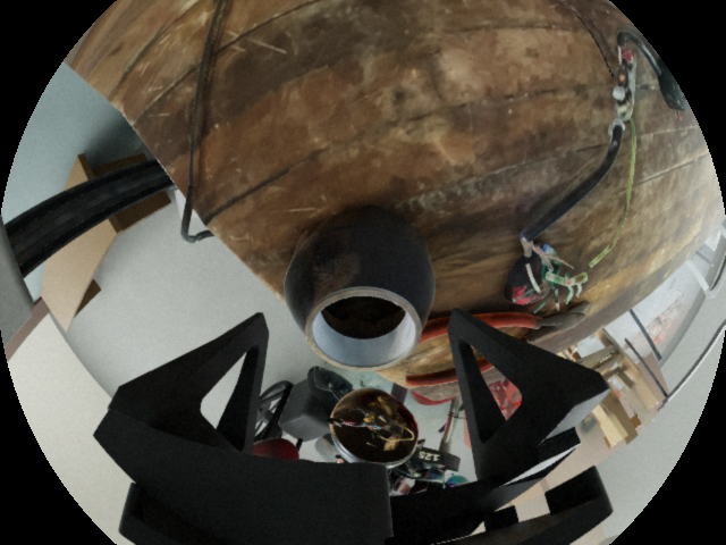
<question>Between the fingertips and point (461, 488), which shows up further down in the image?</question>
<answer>point (461, 488)</answer>
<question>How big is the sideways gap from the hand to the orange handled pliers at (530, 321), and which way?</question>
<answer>13.2 centimetres right</answer>
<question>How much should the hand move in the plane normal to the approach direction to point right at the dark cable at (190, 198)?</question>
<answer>9.4 centimetres left and 5.6 centimetres up</answer>
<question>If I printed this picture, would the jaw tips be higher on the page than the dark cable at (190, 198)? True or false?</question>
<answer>false</answer>
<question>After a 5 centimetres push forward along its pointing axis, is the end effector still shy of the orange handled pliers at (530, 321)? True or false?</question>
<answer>false</answer>
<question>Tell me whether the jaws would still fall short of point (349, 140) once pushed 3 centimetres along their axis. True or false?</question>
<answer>true</answer>
